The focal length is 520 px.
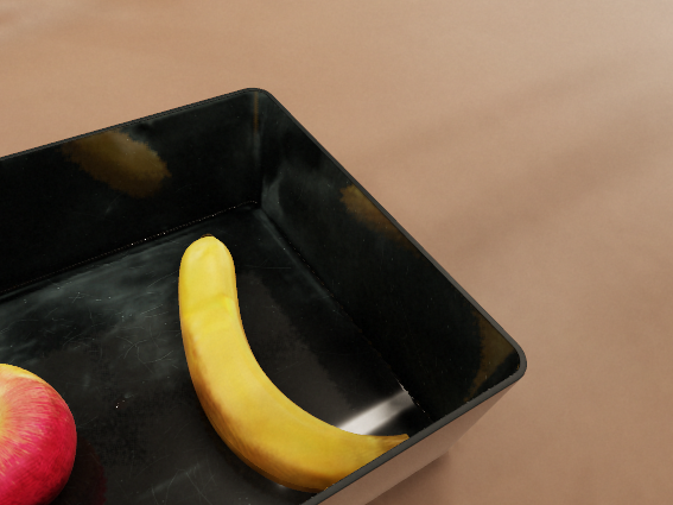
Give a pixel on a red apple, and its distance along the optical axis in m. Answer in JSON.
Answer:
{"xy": [18, 422], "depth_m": 0.201}

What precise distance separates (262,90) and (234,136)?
3.6 cm

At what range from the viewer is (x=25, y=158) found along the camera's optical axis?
10.75 inches

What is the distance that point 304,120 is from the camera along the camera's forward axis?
0.494 m

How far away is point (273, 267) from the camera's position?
1.199ft

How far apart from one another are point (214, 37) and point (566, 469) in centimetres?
52.1

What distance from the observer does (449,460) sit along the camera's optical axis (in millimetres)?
296

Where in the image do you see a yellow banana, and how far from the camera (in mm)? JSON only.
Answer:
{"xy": [258, 442], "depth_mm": 247}

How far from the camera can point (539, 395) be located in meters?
0.335

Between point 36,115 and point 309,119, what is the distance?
24.9 centimetres

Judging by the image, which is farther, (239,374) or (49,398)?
(239,374)

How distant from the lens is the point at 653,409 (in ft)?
1.119

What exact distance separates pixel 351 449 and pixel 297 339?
8.9 cm

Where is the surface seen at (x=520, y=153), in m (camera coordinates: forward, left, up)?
(0.501, -0.159, 0.085)

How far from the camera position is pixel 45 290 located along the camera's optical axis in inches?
12.66

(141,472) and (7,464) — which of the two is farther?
(141,472)

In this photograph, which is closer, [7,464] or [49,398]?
[7,464]

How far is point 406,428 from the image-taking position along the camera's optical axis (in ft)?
0.989

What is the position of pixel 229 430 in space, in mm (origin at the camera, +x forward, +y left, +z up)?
(253, 56, -92)
